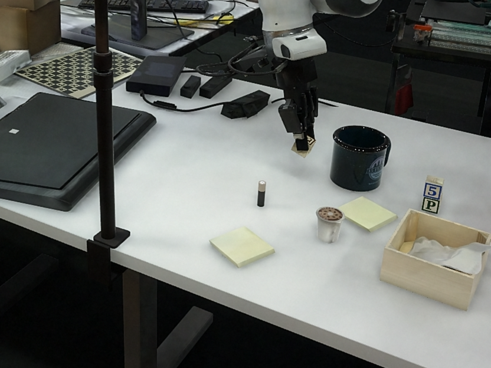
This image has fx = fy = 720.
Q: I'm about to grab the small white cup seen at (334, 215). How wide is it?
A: 0.04 m
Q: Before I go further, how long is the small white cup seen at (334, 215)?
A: 0.06 m
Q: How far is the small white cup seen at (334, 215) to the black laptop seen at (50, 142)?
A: 0.59 m
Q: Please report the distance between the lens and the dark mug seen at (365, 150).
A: 1.31 m
